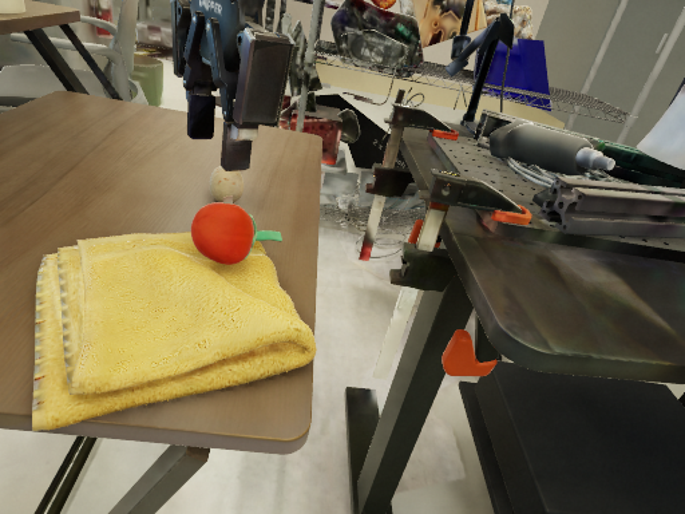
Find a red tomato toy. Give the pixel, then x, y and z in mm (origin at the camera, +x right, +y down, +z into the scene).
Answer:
(222, 221), at (-95, -28, 356)

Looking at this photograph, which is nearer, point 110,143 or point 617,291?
point 617,291

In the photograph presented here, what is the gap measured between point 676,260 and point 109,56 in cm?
151.6

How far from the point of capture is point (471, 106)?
0.796 metres

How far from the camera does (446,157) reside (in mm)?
574

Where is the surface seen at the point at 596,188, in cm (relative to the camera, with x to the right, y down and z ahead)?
(23.8, -6.5, 42.1)

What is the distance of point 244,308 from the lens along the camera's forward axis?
31.0 centimetres

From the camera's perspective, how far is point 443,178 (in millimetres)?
401

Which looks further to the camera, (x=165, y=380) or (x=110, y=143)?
(x=110, y=143)

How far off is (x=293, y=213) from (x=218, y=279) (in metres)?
0.206

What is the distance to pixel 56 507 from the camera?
60.7 cm

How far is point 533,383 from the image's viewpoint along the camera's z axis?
1.010m

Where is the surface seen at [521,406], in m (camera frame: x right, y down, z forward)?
(0.376, 0.314, 0.943)

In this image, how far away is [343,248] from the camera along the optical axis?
192.0 centimetres

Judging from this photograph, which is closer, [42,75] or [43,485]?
[43,485]

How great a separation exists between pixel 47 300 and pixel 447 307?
1.492 feet

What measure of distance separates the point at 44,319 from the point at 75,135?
0.387 metres

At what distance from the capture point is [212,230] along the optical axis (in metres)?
0.354

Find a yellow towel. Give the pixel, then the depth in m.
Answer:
(115, 293), 0.328 m
